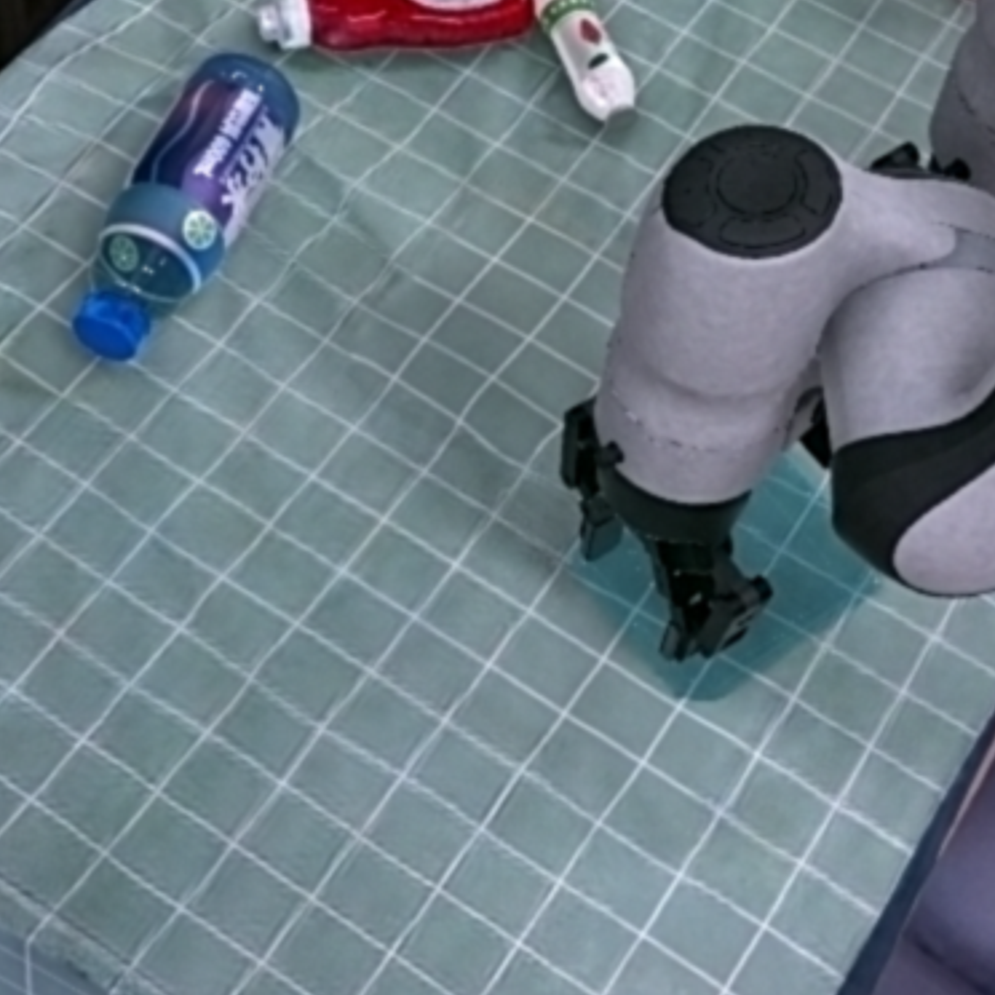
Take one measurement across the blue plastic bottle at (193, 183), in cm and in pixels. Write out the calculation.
Physical size: about 6.9 cm
Opposite edges: (142, 155), (248, 214)
Size in the image = sqrt((248 - 142)^2 + (214 - 155)^2) = 121 px
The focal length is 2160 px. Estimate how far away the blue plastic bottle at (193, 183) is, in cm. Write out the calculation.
Depth = focal length * physical size / size in the image = 2160 * 6.9 / 121 = 123.2 cm
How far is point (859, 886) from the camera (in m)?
1.077
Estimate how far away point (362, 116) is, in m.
1.356
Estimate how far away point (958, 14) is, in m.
1.473
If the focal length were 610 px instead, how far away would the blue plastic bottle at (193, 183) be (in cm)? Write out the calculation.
Depth = focal length * physical size / size in the image = 610 * 6.9 / 121 = 34.8 cm
